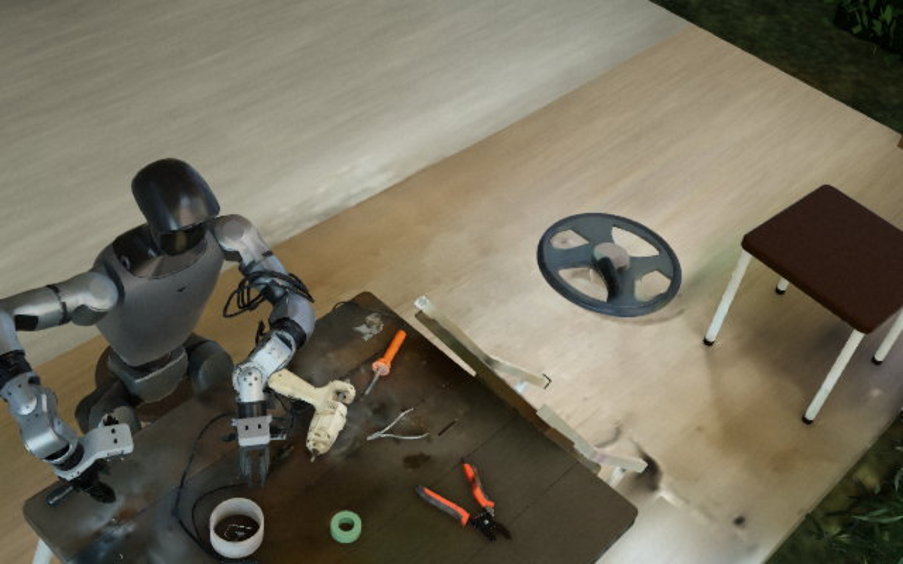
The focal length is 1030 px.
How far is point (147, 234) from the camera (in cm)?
170.9
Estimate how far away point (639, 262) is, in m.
3.38
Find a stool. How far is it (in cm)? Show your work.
Pixel: (813, 241)
Endpoints: (742, 240), (863, 334)
Size in pixels = sqrt((863 - 742)**2 + (334 - 240)**2) = 153 px
Real size ~ 42.1 cm
Distance from the camera = focal length * real size / size in pixels = 1030 * 42.1 / 153 = 283.4 cm
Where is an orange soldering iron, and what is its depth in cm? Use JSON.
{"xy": [380, 365], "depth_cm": 199.3}
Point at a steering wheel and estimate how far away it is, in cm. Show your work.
Pixel: (613, 270)
Endpoints: (538, 241), (679, 288)
Size in pixels = sqrt((679 - 538)**2 + (288 - 241)**2) = 149 px
Real size ~ 47.9 cm
Distance from the camera = focal length * real size / size in pixels = 1030 * 47.9 / 149 = 331.1 cm
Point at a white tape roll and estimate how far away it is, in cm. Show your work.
Pixel: (234, 549)
Endpoints: (237, 498), (237, 558)
Size in pixels = 558 - 498 = 60 px
Real size ~ 9.8 cm
Distance from the camera = focal length * real size / size in pixels = 1030 * 9.8 / 60 = 168.2 cm
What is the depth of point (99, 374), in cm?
237.2
